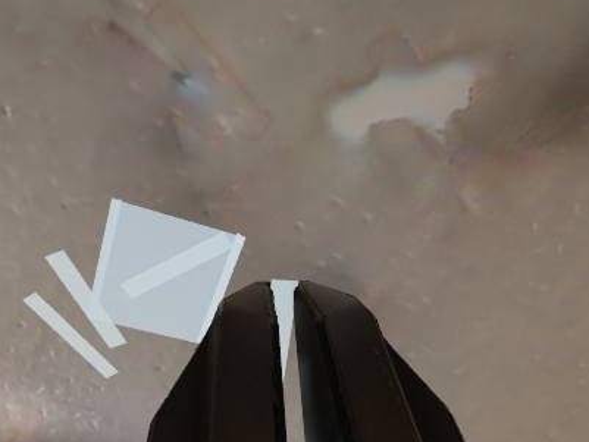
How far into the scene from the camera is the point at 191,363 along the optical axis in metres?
0.068

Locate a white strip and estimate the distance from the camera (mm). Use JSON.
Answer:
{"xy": [53, 319], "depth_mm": 132}

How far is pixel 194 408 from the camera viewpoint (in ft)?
0.198

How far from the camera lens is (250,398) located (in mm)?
54

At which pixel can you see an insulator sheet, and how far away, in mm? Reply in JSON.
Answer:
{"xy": [169, 297], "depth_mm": 129}

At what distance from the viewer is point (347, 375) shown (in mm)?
58

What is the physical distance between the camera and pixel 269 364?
0.059 m

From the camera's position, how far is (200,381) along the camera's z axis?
0.213ft

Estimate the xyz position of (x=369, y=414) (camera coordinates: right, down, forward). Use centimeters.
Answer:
(0.8, 2.2, 5.3)

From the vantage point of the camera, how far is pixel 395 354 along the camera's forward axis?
0.236ft

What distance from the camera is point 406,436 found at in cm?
5.0
